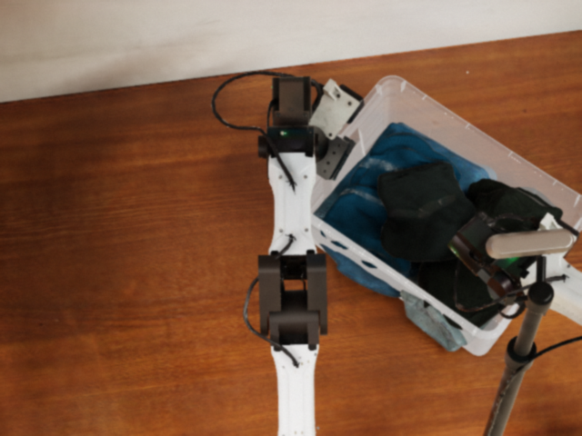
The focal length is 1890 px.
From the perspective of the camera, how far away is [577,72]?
3.06 metres

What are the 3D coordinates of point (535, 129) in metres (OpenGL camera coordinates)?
(0.389, 0.141, -3.017)

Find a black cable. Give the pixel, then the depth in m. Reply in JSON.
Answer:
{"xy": [564, 342], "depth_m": 2.074}

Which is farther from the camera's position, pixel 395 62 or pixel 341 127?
pixel 395 62

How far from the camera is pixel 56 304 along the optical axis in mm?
2903

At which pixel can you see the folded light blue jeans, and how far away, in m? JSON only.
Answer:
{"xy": [444, 331], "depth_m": 2.818}

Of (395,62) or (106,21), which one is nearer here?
(106,21)

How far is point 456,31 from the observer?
3.04 metres

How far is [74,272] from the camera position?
9.596 ft

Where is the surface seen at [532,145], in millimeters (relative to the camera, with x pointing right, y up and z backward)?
(383, 115, -3005)

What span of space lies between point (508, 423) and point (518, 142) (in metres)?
0.47

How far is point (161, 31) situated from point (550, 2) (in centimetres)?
61.9

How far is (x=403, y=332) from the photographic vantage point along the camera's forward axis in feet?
9.44

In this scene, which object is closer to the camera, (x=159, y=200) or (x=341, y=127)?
(x=341, y=127)

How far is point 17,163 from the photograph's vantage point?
3.01 m

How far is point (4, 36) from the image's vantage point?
9.416 feet

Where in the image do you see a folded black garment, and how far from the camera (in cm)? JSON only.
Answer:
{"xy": [423, 211], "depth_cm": 280.5}

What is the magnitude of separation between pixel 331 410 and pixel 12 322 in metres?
0.51

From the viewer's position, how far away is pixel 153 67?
9.896ft

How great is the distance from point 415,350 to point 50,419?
21.94 inches
